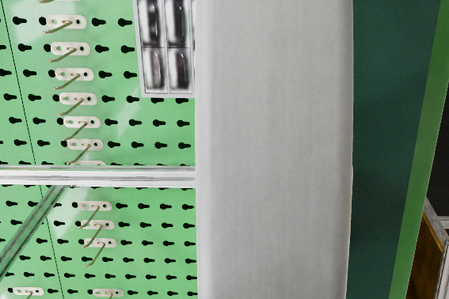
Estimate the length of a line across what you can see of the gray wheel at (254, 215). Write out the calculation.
Actual size ≈ 3.5 cm
Opposite edges: (196, 215), (350, 215)
Size in the image = 350 - 196 = 154 px
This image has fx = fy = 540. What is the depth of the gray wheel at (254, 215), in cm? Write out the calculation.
Distance = focal length · actual size / size in the image = 540 · 3.5 / 154 = 12.3 cm
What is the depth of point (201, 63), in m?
0.119
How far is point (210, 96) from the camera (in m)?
0.118
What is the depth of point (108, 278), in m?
1.335
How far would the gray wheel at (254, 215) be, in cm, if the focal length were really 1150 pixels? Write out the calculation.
Distance = focal length · actual size / size in the image = 1150 · 3.5 / 154 = 26.1 cm
